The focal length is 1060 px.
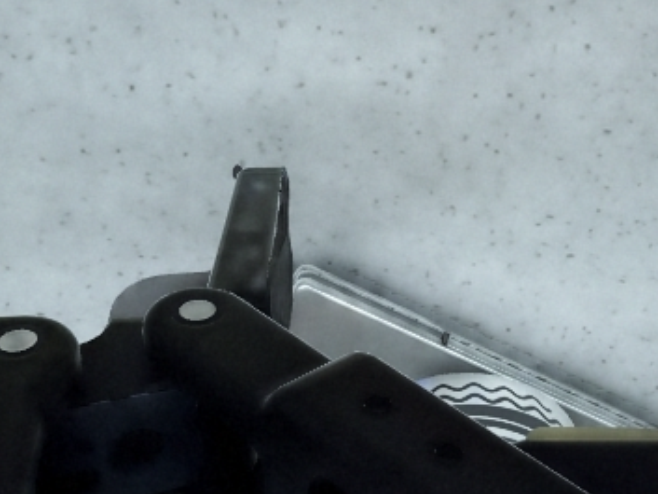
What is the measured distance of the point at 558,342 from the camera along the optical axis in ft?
1.16

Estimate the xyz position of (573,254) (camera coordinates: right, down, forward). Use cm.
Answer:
(7.8, 0.2, 33.4)

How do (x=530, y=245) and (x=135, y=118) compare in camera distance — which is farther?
(x=530, y=245)

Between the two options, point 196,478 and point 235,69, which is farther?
point 235,69

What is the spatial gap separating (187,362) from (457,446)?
0.03 metres

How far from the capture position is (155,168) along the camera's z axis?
1.053 ft

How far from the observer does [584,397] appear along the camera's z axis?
345 mm

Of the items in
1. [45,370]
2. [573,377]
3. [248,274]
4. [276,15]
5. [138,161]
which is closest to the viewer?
[45,370]

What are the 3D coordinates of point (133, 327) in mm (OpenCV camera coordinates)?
(-23, 9, 124)

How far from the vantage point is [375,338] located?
1.075 ft

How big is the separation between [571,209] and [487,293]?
0.04 m

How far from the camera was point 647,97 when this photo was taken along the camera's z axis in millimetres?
302

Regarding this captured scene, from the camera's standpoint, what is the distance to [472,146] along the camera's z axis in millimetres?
313

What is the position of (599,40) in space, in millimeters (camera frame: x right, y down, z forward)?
(75, -57, 293)

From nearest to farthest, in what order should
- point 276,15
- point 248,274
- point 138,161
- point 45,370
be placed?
point 45,370
point 248,274
point 276,15
point 138,161

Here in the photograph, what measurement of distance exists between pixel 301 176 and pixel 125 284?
71 mm

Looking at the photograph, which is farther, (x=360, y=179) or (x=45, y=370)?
(x=360, y=179)

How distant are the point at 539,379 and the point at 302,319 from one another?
0.08 meters

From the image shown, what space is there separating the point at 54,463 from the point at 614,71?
0.745 ft

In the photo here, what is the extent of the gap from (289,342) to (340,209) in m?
0.22

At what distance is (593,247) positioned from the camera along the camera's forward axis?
13.07 inches

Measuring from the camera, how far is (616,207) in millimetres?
324

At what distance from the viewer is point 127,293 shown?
0.429 feet
